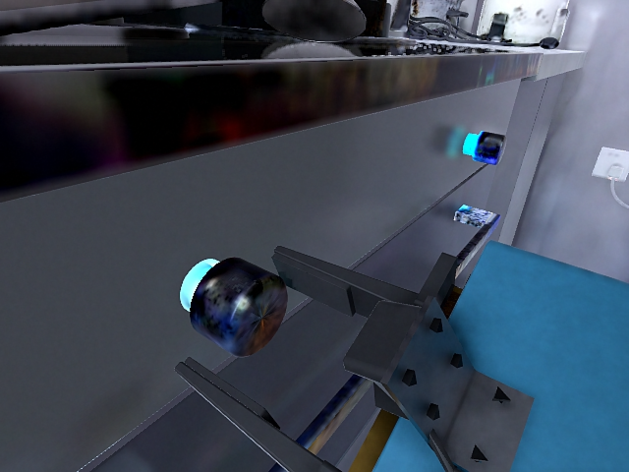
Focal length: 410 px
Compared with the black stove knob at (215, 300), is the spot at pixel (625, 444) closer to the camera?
yes

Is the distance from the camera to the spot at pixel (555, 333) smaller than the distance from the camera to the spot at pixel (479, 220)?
yes

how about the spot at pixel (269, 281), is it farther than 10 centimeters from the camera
yes

